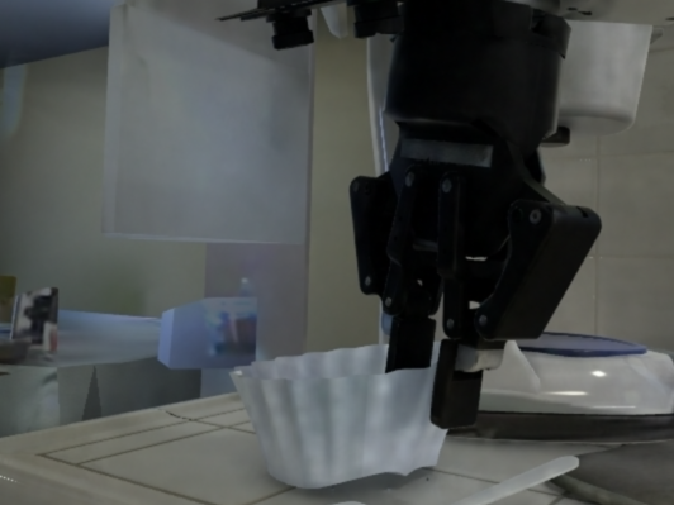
how far away is the white fluted container near (393, 432) from the camera in this shot
Measure in centimeters. Return JSON.
Answer: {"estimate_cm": 33.6}
Roughly how far is pixel (36, 357) from pixel (630, 210) in the actual scene, in centimeters? Return JSON.
Answer: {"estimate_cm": 161.1}
Which has more distance from the camera: pixel (526, 206) or pixel (241, 339)? Return JSON.
Answer: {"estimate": "pixel (241, 339)"}
What distance is pixel (521, 268) from the camera at, in centimeters? Return JSON.
Answer: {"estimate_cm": 26.4}
Figure out the depth difference between pixel (36, 357) and the closer pixel (414, 80)
Measure in centimeters. Return JSON.
Answer: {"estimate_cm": 163.0}
